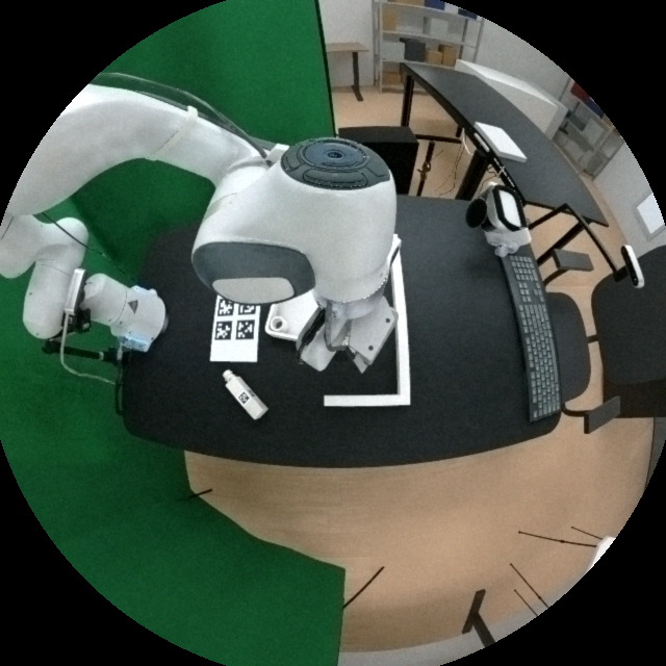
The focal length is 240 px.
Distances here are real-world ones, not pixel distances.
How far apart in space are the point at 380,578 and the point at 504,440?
4.375 feet

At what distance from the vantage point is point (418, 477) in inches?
41.72

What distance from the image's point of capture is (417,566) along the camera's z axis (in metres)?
0.900

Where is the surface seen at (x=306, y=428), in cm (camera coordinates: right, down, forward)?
(-5.6, 20.2, 48.1)

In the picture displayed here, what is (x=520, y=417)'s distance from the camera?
0.433 meters

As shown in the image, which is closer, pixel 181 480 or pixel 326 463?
pixel 326 463

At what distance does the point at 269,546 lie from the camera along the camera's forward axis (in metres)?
0.965

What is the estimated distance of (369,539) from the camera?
98.9 cm

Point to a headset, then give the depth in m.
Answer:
(496, 213), 0.474 m

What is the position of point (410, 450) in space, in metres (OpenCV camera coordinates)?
(0.164, 0.247, 0.450)

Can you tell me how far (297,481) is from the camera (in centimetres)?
111.2

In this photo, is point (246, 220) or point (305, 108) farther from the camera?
point (305, 108)

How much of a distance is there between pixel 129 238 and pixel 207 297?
715 mm

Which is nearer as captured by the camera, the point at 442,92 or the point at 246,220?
the point at 246,220

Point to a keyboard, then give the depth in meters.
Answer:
[535, 342], 0.449 meters

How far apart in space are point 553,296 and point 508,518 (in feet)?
4.431

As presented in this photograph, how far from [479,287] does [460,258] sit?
0.089 meters

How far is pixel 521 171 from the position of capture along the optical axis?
609 millimetres

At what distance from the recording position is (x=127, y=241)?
0.774 meters
